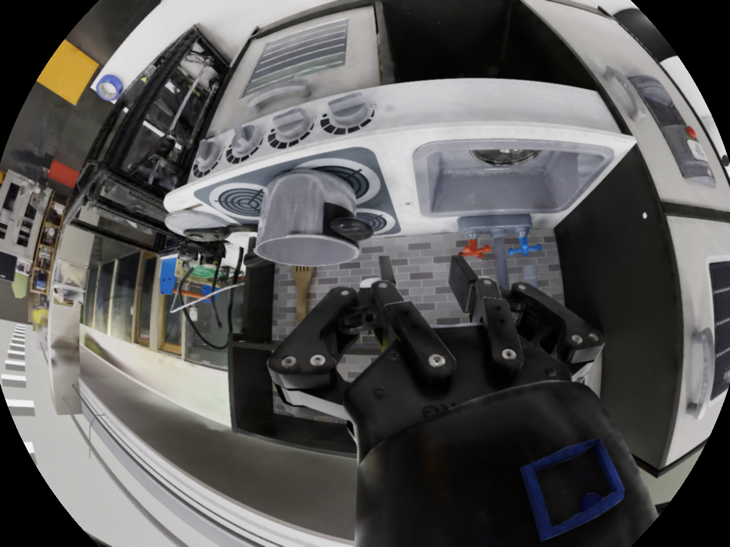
[request] Up or down, and how much, to bring the fingers in line with the hob knob at (210,155) in the wrist camera picture? Give it in cm. Leave out the unit. Positive means down.
[reply] -8.4
[request] How far are the pincers' tips from the grey pot at (304,203)? Give it in cm. Leave out the unit.
[reply] 14.4
[request] distance gripper fingertips→the spot at pixel (392,99)? Give it in cm. Leave out the unit.
[reply] 20.3
[request] What is the lateral distance, with direction, from the gripper tips to the hob knob at (210,155)? Give it in cm. Leave out the unit. Positive means right.
[reply] -25.0
